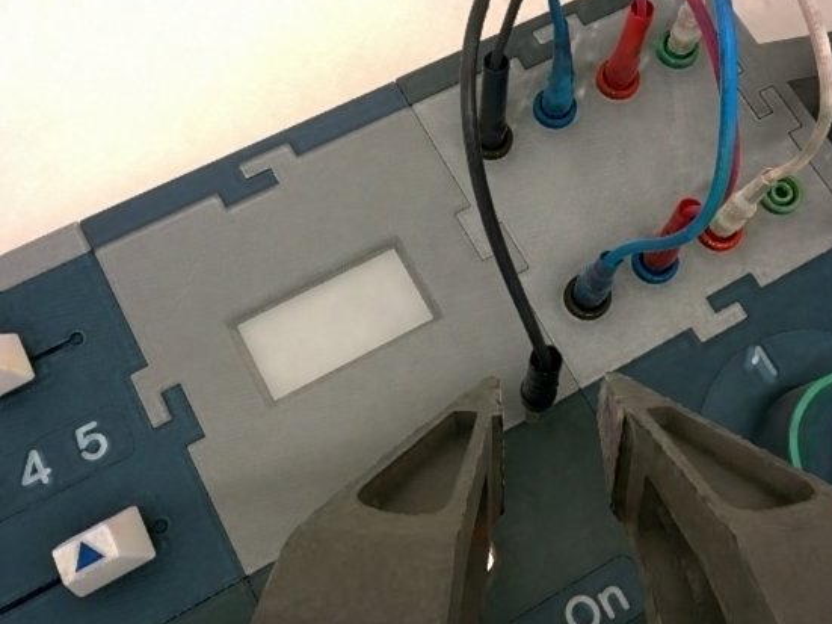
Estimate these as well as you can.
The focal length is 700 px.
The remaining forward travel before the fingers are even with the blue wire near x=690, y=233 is 2 centimetres.
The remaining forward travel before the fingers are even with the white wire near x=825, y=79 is 3 centimetres.
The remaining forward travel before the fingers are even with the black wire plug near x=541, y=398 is 2 centimetres.
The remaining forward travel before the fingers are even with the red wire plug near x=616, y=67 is 11 centimetres.
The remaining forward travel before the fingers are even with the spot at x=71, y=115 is 19 centimetres.
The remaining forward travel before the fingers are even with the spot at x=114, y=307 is 5 centimetres.
